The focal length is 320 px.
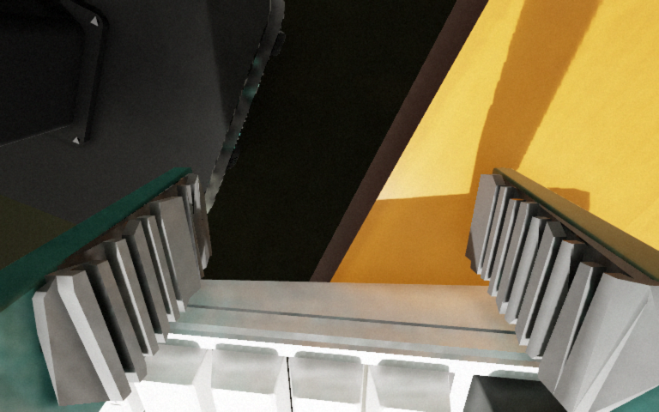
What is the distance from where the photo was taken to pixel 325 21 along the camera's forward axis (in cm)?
72.0

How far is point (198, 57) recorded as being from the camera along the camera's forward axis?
40.6 centimetres

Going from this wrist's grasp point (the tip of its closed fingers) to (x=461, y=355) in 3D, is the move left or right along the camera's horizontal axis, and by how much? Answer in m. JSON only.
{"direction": "right", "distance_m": 0.027}

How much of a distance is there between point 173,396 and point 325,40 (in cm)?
78.3

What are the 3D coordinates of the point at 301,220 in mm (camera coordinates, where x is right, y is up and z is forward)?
(-81, -41, 946)

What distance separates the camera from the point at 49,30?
1.113 feet

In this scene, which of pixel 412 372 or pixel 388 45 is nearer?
pixel 412 372

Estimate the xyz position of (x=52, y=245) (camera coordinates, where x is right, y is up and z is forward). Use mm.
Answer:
(-39, -5, 45)

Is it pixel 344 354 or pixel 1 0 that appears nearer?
pixel 344 354

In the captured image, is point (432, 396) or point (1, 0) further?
point (1, 0)

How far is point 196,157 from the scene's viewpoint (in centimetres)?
46.5

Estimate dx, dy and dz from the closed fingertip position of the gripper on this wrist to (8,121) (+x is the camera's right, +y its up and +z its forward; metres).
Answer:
(-0.339, 0.091, 0.257)

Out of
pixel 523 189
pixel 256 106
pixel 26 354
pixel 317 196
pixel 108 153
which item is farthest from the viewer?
pixel 317 196

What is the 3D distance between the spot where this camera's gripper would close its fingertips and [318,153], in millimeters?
787

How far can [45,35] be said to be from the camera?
1.099 ft

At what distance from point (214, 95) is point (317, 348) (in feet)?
1.380

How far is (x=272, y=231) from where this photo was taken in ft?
3.168

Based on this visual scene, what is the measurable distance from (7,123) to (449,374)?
0.466 metres

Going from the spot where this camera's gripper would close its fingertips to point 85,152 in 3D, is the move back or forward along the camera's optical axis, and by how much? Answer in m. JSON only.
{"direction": "forward", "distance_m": 0.384}

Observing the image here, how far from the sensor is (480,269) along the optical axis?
7.7 cm

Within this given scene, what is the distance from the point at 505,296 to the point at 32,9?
1.635 feet

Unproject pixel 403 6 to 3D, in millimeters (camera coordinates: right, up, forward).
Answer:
(161, 434, 704)

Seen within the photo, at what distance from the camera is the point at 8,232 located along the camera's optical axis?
38.99 inches

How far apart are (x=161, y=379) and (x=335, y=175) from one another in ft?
2.681

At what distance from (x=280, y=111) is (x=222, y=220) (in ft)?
1.204

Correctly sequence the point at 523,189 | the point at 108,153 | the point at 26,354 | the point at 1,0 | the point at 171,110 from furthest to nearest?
the point at 108,153 → the point at 171,110 → the point at 1,0 → the point at 523,189 → the point at 26,354

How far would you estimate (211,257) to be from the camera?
39.88 inches
